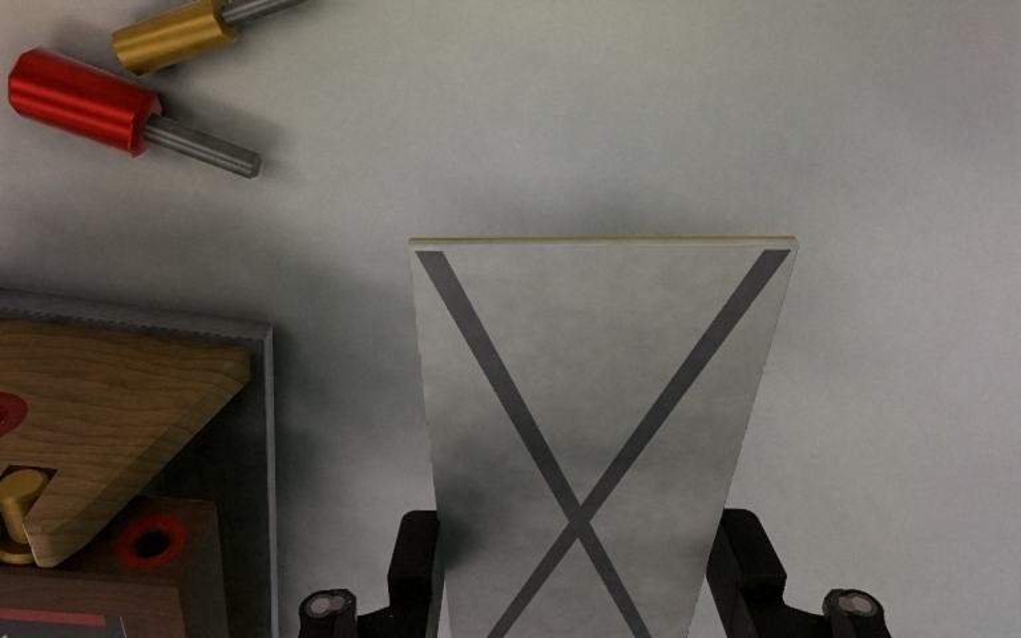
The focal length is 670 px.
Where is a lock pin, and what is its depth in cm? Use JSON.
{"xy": [114, 120], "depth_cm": 15.5}
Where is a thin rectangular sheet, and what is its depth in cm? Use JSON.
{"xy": [608, 371], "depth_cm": 10.9}
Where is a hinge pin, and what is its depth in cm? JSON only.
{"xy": [164, 49], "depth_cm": 15.2}
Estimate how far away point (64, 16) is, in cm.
15.7
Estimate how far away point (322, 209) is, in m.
0.187
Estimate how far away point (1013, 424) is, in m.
0.245
